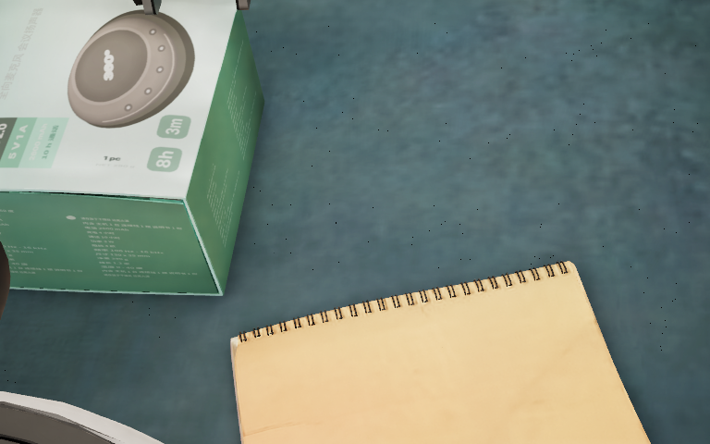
> Can you tell me which is farther away, the point at (671,367) or the point at (328,55)?
[a] the point at (328,55)
[b] the point at (671,367)
[a]
> Estimate the distance that separates the point at (671,367) and the point at (580,198).
[a] 130mm
[b] 243mm
[a]
> camera to the point at (46,76) distance pls
[a] 1344mm
[b] 662mm
[b]
> What's the depth to the point at (284,287)?
[a] 68mm
[b] 313mm
[c] 146mm
[d] 671mm
[d]
